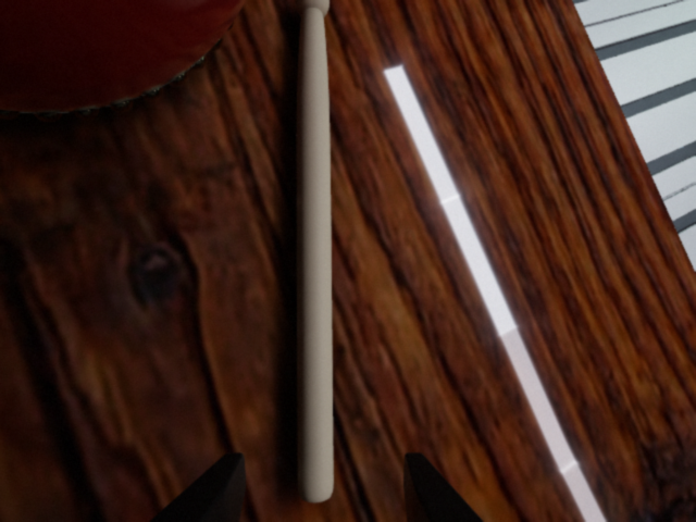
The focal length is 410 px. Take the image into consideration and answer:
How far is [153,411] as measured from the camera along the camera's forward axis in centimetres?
16.0

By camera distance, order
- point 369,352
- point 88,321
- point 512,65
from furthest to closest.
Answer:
1. point 512,65
2. point 369,352
3. point 88,321

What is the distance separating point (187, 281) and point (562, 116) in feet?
0.742

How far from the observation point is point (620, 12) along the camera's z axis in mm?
274

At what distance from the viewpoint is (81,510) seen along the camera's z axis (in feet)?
0.487

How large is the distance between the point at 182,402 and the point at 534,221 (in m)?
0.195

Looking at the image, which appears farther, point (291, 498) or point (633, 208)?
point (633, 208)

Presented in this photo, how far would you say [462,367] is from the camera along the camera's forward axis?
20.0 cm

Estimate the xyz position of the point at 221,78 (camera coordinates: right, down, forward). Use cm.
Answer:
(-5.7, -8.3, 18.6)

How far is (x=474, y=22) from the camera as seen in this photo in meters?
0.234

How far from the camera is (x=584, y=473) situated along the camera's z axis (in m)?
0.212

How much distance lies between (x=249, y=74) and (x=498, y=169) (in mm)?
137

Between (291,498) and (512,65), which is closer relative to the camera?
(291,498)

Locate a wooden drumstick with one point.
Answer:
(315, 211)

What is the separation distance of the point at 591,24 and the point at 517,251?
168 mm

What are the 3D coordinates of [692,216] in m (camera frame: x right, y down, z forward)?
(0.228, -0.029, 0.272)

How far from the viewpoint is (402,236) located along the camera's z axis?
201mm

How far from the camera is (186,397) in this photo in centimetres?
16.4
